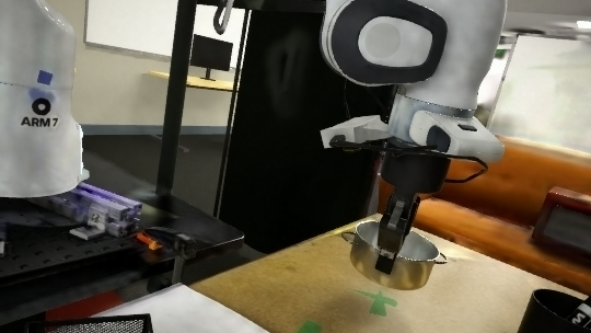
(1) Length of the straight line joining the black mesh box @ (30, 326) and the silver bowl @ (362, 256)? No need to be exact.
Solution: around 0.39 meters
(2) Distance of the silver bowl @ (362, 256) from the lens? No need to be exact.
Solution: around 0.56 meters
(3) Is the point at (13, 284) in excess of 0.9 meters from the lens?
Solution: no
